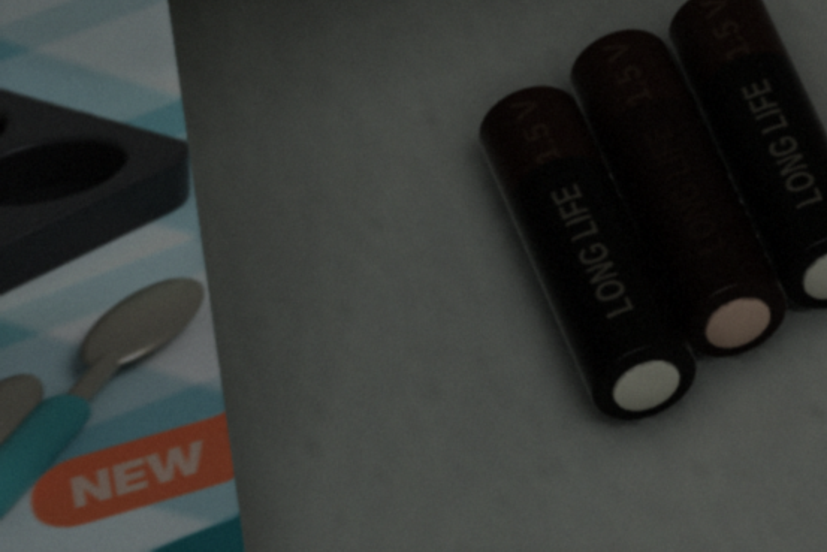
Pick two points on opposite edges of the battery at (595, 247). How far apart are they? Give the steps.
Actual size ≈ 1.4 cm
Edge pixels: (537, 275), (635, 229)
Size in pixels = √((635 − 537)² + (275 − 229)²) = 108 px
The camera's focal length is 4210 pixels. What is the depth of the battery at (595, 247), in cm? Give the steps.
Depth = focal length × actual size / size in pixels = 4210 × 1.4 / 108 = 54.6 cm
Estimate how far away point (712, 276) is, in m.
0.534
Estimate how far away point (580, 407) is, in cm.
53.8
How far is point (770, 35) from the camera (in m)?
0.565
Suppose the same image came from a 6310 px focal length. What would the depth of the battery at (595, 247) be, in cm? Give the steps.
Depth = focal length × actual size / size in pixels = 6310 × 1.4 / 108 = 81.8 cm
